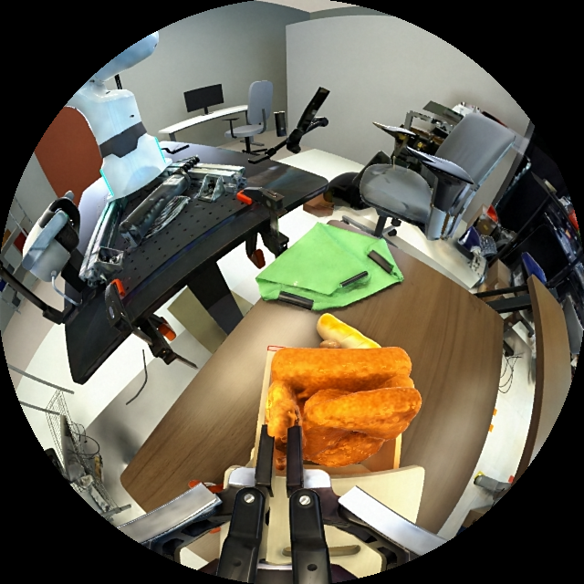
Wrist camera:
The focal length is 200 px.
Q1. Does the green cloth at (330, 255) lie closer than 60 cm to the tips of the claw? (yes/no)
A1. yes

